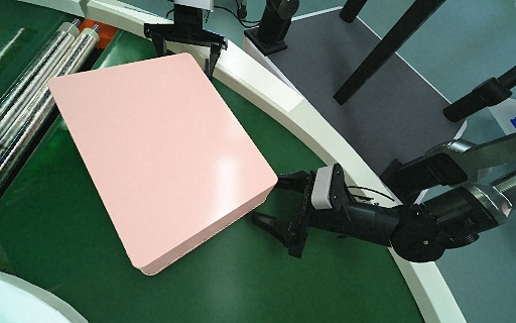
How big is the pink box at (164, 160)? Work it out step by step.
Real size ≈ 30.2 cm
Edges: (103, 68), (214, 234)
Size in the image = √((214 − 103)² + (234 − 68)²) = 200 px
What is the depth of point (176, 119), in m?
0.318
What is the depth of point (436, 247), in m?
0.266
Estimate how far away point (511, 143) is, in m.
0.348
